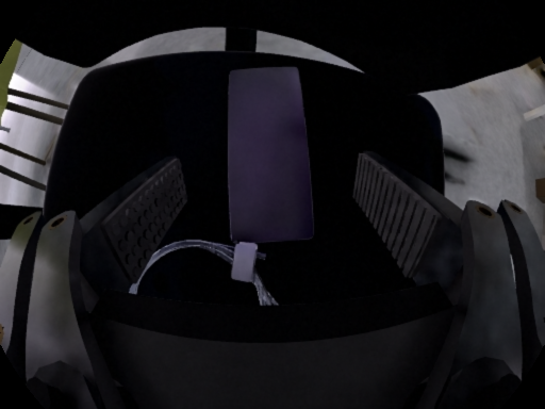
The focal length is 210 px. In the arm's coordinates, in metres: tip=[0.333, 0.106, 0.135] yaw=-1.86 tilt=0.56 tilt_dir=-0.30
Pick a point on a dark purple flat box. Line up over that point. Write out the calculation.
Dark purple flat box: at (268, 144)
Where the gripper would land: (270, 183)
Error right in the image ≈ -0.001 m
Error up in the image ≈ 0.030 m
Image right, in the arm's axes = (cos(yaw), sin(yaw)) = (cos(-1.86), sin(-1.86)) = (-0.285, -0.958)
Image up, in the arm's axes = (-sin(yaw), cos(yaw)) = (0.958, -0.285)
Move = error right × image right + error up × image up = -0.001 × (-0.285, -0.958) + 0.030 × (0.958, -0.285) = (0.029, -0.008) m
Goal = tip + move = (0.333, 0.106) + (0.029, -0.008) = (0.362, 0.098) m
Length of the move = √(0.029² + (-0.008)²) = 0.030 m
Already lined up (within 0.02 m)? 0.030 ≥ 0.02, so no
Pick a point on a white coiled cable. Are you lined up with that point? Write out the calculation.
White coiled cable: at (242, 258)
Where the gripper would land: (270, 183)
Error right in the image ≈ -0.022 m
Error up in the image ≈ -0.053 m
Image right, in the arm's axes = (cos(yaw), sin(yaw)) = (cos(-1.86), sin(-1.86)) = (-0.285, -0.958)
Image up, in the arm's axes = (-sin(yaw), cos(yaw)) = (0.958, -0.285)
Move = error right × image right + error up × image up = -0.022 × (-0.285, -0.958) + (-0.053) × (0.958, -0.285) = (-0.045, 0.036) m
Goal = tip + move = (0.333, 0.106) + (-0.045, 0.036) = (0.288, 0.142) m
Length of the move = √((-0.045)² + 0.036²) = 0.058 m
Lined up (within 0.02 m)? 0.058 ≥ 0.02, so no
